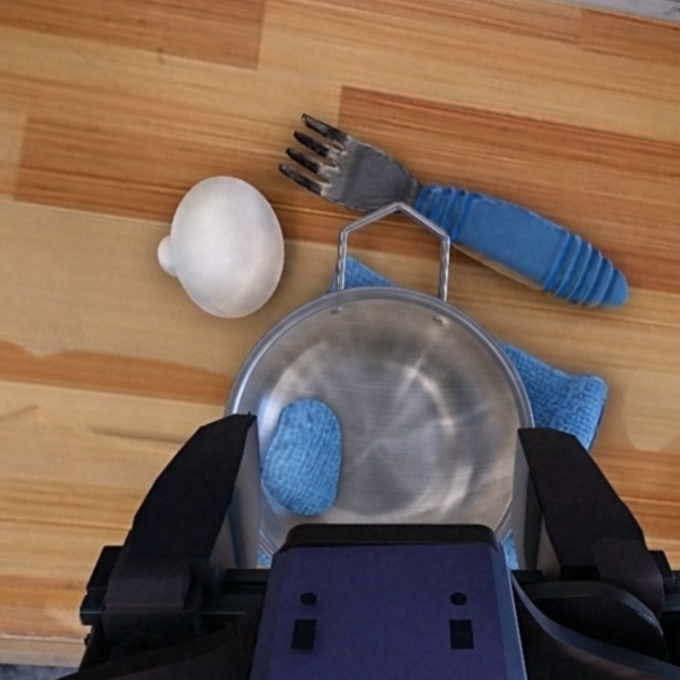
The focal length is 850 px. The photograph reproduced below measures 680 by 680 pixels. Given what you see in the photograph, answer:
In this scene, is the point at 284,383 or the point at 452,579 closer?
the point at 452,579

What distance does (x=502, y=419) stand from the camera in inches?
10.96

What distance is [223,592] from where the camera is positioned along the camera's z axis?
141 millimetres

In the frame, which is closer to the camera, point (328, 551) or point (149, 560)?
point (328, 551)

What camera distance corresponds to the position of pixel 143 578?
0.131 m

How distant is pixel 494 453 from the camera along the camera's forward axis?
28.1cm

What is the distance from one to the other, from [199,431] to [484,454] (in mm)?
143

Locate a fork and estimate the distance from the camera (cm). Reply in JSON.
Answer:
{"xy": [481, 216], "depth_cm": 29.8}

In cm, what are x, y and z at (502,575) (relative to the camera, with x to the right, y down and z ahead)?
(1.9, 2.8, 9.9)

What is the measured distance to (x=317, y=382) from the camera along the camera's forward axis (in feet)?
0.949

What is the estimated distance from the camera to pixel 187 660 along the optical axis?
0.114 metres

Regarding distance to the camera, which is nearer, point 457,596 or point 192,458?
point 457,596

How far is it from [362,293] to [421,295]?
0.062ft

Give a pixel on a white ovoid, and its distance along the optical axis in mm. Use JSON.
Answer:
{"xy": [238, 221], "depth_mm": 266}

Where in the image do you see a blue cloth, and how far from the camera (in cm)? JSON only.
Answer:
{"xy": [314, 449], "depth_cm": 28.1}

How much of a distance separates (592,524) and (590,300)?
17.9cm

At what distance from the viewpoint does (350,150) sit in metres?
0.309

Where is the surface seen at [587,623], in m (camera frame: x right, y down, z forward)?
(0.036, 0.041, 0.119)

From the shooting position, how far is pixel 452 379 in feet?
0.951

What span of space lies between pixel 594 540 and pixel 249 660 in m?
0.058
